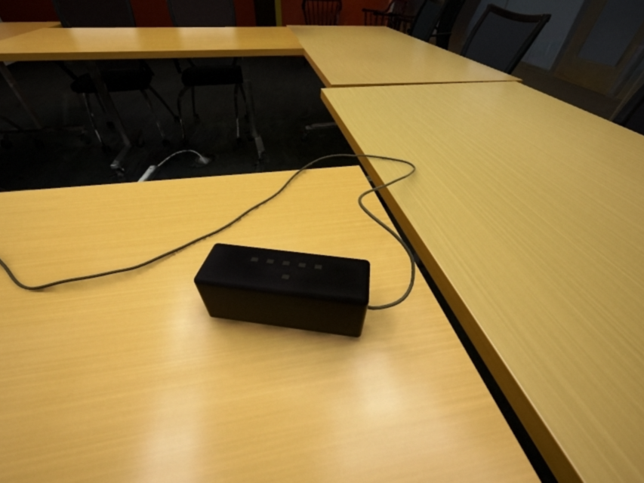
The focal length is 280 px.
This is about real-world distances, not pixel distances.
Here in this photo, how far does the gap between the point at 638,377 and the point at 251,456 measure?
397 mm

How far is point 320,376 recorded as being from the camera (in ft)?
0.98

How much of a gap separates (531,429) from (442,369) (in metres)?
0.09

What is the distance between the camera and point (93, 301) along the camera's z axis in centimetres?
35.9

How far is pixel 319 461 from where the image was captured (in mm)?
247

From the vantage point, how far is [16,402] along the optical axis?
27.4 centimetres

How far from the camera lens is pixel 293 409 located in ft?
0.91

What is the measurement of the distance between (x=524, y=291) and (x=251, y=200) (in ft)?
1.47

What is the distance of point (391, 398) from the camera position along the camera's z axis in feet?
0.94

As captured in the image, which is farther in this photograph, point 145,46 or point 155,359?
point 145,46

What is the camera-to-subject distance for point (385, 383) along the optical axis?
295mm

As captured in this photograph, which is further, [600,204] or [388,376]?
[600,204]

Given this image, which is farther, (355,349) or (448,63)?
(448,63)

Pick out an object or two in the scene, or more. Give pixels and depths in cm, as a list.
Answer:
- black cable (389,306): 30.8 cm
- black speaker (341,285): 29.3 cm

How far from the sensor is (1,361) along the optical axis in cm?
30.2

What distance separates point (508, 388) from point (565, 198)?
41.5cm

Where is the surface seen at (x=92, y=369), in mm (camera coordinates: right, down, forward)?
(-243, 135, 298)

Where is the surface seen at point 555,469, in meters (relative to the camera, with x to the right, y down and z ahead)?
(0.212, 0.207, 0.260)
